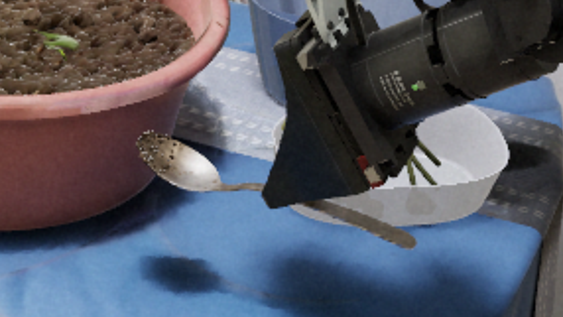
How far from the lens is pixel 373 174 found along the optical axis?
2.777 ft

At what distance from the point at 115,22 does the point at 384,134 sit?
354mm

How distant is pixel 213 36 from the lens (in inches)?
40.65

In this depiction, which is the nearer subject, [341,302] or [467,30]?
[467,30]

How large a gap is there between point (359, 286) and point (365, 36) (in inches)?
8.89

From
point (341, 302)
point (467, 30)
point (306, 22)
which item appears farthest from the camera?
point (341, 302)

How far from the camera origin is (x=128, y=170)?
1038 millimetres

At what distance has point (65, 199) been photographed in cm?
101.4

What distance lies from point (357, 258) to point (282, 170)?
0.16 metres

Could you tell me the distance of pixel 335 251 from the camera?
1.04 m

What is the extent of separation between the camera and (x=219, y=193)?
42.95 inches

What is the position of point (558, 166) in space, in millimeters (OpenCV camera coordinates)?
(221, 6, 1176)

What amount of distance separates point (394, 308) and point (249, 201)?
15.6 centimetres

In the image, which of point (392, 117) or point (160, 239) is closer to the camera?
point (392, 117)

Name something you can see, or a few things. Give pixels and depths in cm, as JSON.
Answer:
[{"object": "metal spoon", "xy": [178, 156], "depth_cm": 95.0}]

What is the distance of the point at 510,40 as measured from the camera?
74.7 cm

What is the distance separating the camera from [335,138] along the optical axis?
2.795ft

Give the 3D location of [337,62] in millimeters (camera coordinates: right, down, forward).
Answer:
(31, -54, 827)
